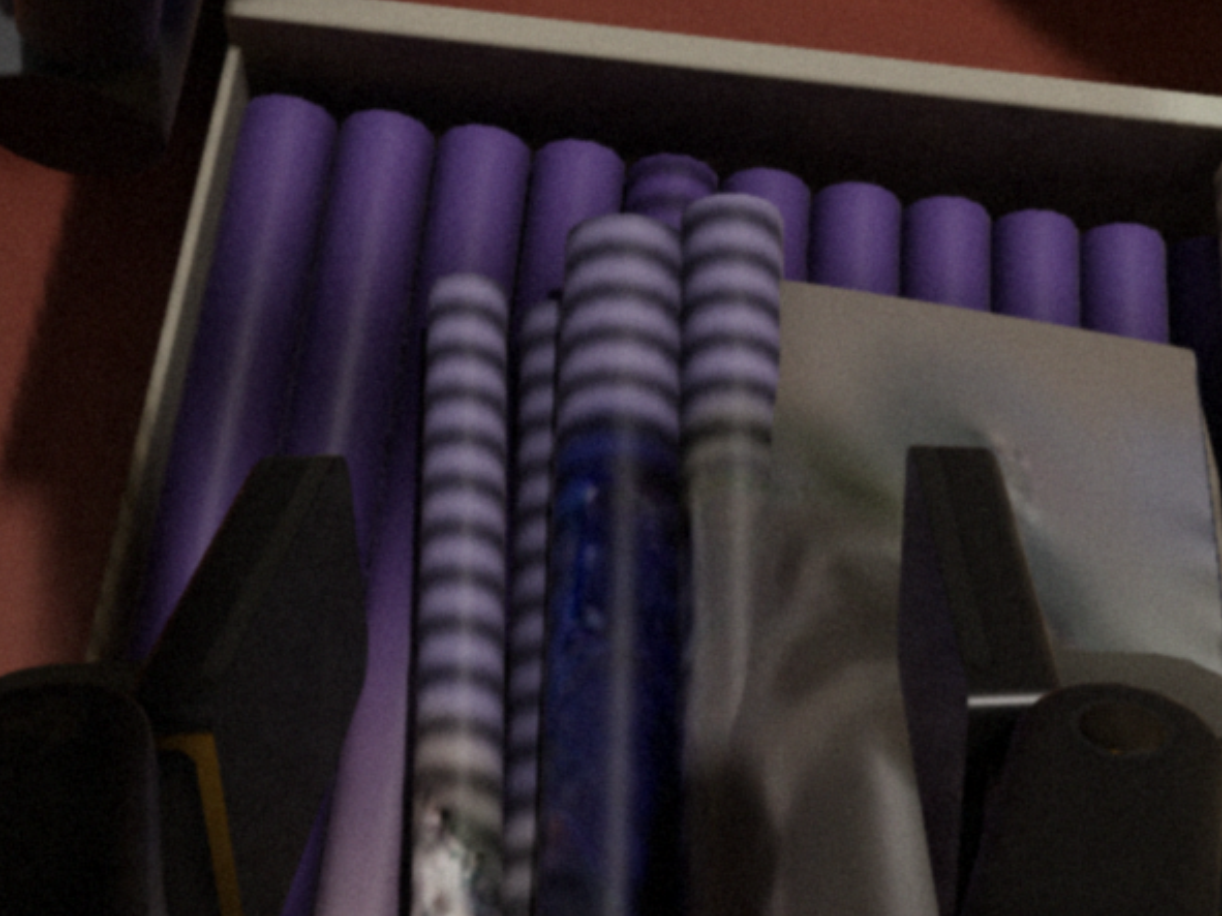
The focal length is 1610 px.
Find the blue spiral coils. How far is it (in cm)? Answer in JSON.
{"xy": [666, 474], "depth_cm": 20.5}
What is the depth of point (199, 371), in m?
0.22
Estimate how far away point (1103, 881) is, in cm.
7.8
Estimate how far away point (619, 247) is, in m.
0.21
